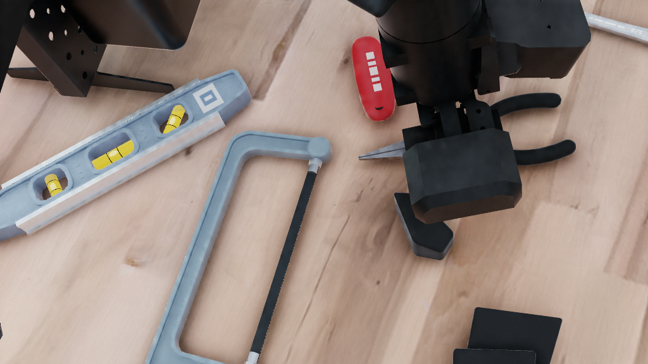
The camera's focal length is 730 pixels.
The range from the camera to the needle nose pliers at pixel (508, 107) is five hundred thirty-seven millimetres.
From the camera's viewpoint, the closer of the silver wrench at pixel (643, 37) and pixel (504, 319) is pixel (504, 319).
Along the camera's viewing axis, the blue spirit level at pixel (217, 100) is five hundred seventy-one millimetres out.
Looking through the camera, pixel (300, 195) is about five hundred thirty-four millimetres away.
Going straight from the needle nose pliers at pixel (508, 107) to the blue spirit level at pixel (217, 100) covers two hundred twenty-two millimetres.
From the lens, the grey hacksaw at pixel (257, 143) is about five hundred fifty-six millimetres away.
